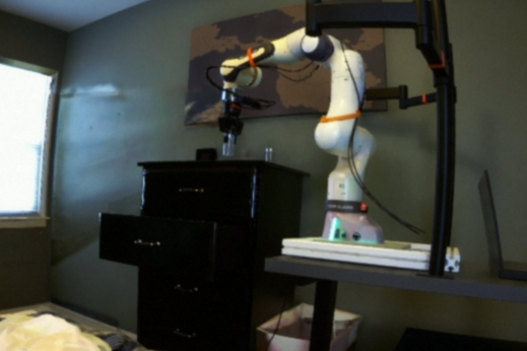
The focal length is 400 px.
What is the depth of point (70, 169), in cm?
297.4
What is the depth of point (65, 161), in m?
3.011
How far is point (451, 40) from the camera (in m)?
1.505
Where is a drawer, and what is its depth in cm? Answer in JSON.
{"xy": [196, 237], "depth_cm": 138.7}
